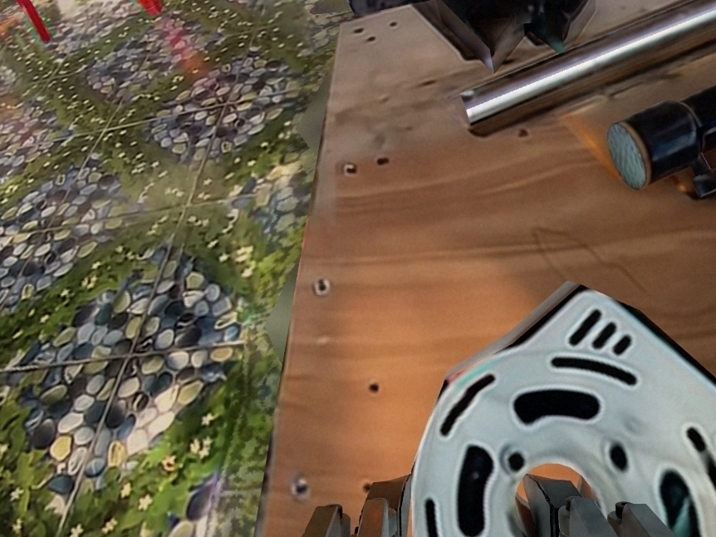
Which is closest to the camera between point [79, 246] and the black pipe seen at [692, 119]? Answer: black pipe seen at [692, 119]
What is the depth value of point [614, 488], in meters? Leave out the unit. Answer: 0.180
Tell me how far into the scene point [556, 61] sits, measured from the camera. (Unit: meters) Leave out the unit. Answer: 0.442
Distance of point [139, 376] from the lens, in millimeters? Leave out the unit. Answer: 1144
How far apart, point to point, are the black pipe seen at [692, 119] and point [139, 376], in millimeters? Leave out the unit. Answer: 1075
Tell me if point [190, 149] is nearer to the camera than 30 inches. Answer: No
